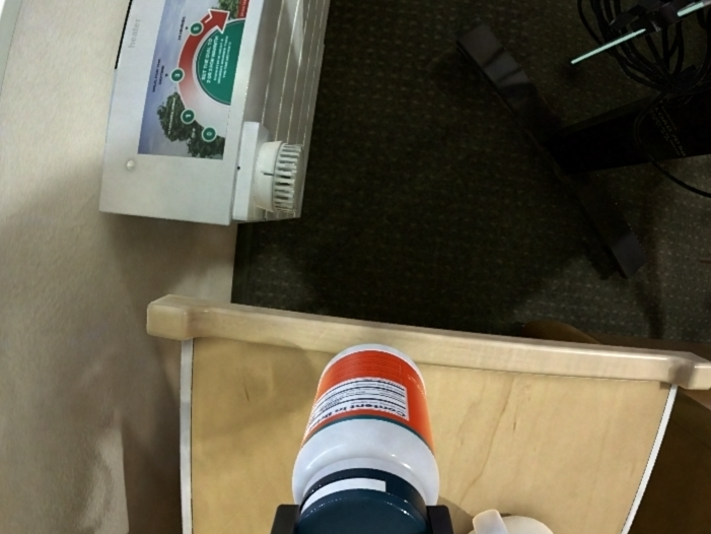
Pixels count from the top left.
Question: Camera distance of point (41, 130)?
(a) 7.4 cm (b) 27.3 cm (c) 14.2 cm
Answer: b

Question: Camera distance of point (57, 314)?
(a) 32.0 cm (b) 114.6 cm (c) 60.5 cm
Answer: a

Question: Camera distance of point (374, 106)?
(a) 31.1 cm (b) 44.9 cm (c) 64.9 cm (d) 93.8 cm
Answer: d

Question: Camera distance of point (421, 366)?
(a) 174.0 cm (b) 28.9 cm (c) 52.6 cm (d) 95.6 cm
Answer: b

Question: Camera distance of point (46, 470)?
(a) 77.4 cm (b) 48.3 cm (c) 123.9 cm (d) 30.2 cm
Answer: d

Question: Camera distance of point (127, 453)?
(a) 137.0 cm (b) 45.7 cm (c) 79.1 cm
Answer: b

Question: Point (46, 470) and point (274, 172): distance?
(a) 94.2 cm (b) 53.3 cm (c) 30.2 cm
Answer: c

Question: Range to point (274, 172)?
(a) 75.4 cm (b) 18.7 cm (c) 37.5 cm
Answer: c

